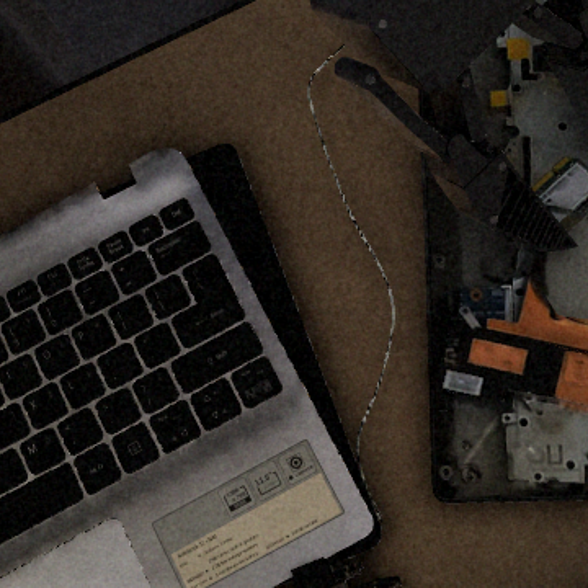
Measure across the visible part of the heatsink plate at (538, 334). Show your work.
Physical size: about 5.0 cm
Edges: (523, 391), (530, 277)
Apparent size = sqrt((530 - 523)^2 + (391 - 277)^2) = 114 px
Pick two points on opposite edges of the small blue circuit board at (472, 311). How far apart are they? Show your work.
Physical size: about 2.7 cm
Edges: (450, 311), (512, 311)
Apparent size = 512 - 450 = 62 px
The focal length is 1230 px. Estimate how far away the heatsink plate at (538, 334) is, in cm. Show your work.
Depth = focal length * physical size / apparent size = 1230 * 5.0 / 114 = 53.9 cm
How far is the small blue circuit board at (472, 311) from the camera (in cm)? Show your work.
Depth = focal length * physical size / apparent size = 1230 * 2.7 / 62 = 53.6 cm
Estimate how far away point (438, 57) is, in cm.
44.7
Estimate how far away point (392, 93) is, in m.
0.461
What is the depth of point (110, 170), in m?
0.580
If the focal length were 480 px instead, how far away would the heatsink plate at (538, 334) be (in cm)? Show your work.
Depth = focal length * physical size / apparent size = 480 * 5.0 / 114 = 21.1 cm
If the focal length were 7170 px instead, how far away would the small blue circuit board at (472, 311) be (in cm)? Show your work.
Depth = focal length * physical size / apparent size = 7170 * 2.7 / 62 = 312.2 cm
